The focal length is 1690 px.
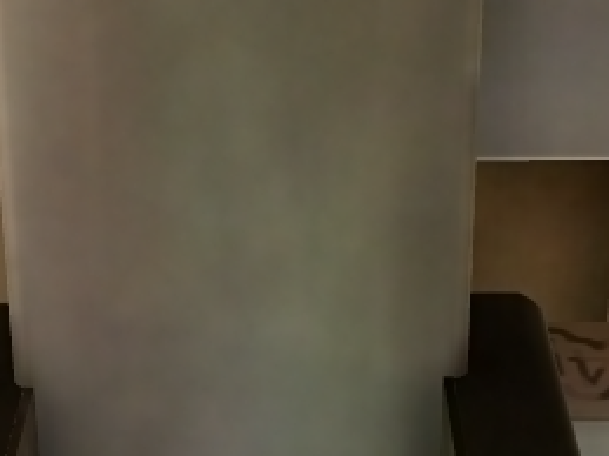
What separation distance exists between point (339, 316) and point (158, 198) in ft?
0.038

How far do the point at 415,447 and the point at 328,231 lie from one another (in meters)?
0.014

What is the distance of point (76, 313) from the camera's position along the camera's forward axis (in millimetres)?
90

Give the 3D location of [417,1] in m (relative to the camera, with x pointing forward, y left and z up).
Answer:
(0.082, -0.005, 0.011)

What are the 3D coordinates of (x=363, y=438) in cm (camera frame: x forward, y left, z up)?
(9.3, -0.3, -1.1)

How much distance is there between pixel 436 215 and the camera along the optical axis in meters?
0.087

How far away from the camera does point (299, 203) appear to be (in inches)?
3.41

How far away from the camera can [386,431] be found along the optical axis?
9.3 cm

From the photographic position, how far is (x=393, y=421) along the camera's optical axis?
0.093 metres

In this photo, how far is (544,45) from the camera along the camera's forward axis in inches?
4.49

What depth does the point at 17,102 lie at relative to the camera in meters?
0.084

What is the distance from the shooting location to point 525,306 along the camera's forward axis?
9.8cm
